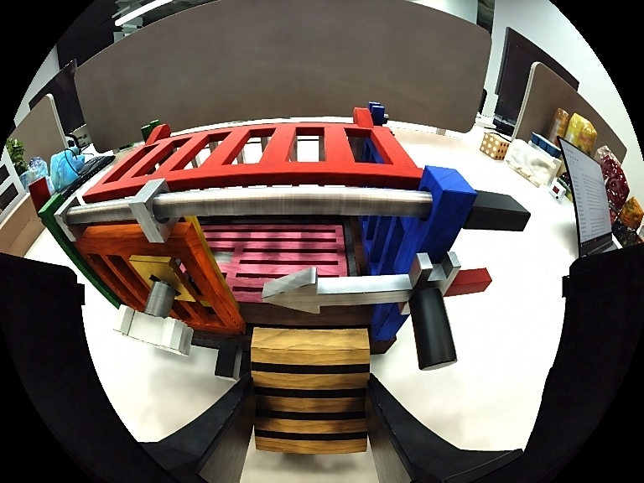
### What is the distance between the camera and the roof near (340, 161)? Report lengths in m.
0.091 m

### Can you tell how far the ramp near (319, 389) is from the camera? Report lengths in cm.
9.1 cm

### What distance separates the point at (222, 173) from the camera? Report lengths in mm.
84 mm

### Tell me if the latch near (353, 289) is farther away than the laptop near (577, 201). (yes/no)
no

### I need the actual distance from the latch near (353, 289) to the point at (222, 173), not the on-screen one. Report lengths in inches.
2.7 in

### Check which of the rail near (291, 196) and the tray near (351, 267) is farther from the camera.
the tray

